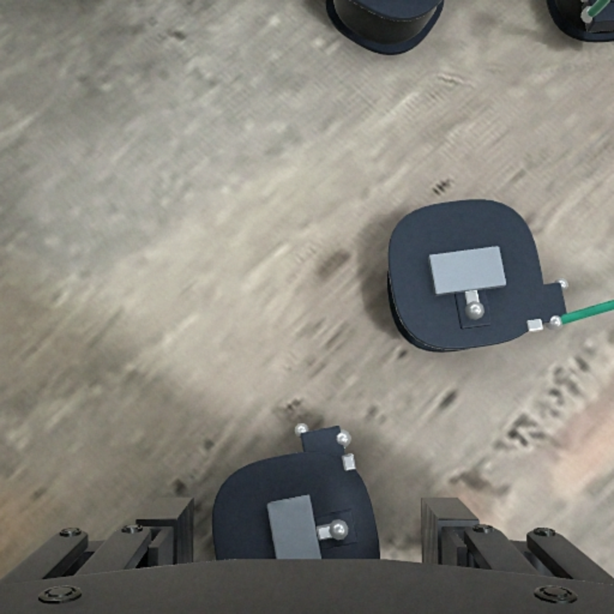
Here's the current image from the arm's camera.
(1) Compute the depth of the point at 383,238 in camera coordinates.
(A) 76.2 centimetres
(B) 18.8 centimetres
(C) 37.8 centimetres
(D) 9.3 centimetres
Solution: B
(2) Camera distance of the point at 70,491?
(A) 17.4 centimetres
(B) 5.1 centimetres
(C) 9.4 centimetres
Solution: A
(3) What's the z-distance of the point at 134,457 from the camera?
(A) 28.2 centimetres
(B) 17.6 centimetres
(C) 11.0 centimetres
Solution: B
